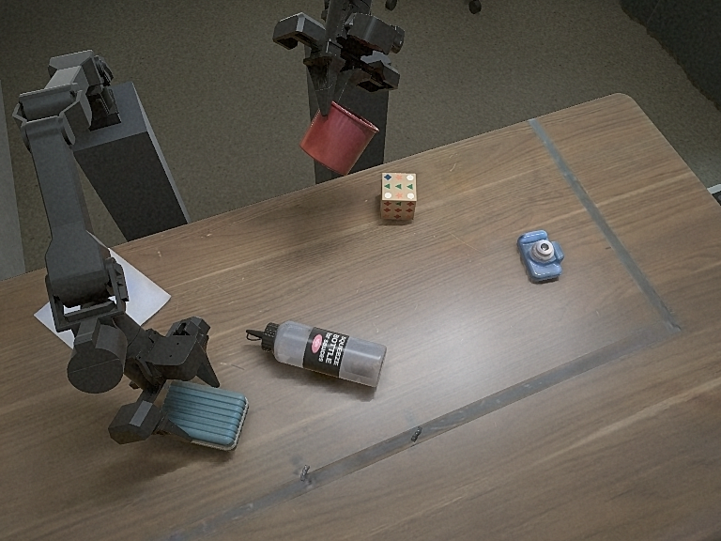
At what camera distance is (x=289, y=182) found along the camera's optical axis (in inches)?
83.86

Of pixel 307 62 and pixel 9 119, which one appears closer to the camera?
pixel 307 62

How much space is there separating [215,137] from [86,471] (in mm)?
1622

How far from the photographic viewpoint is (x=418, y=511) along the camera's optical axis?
795 mm

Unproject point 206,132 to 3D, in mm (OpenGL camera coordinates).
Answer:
(-584, 520, -2236)

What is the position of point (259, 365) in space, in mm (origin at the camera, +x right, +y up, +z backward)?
(-152, -143, -889)

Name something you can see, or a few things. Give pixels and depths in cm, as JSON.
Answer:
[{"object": "clear grey bottle", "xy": [311, 353], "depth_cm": 83.9}, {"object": "red cup", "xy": [320, 139], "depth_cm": 80.5}, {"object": "cube", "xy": [401, 206], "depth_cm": 98.4}]

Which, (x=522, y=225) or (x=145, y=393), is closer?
(x=145, y=393)

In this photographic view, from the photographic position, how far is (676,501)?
806 millimetres

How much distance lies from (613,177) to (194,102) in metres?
1.728

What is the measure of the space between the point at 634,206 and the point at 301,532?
0.769 metres

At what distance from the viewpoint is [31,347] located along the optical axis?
0.897 metres

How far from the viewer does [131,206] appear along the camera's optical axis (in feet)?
4.142

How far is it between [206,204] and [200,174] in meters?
0.137

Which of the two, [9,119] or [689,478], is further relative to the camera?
[9,119]

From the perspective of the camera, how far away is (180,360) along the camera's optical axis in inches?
28.16

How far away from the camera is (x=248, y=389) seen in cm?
87.2

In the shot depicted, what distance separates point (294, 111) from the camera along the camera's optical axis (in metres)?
2.295
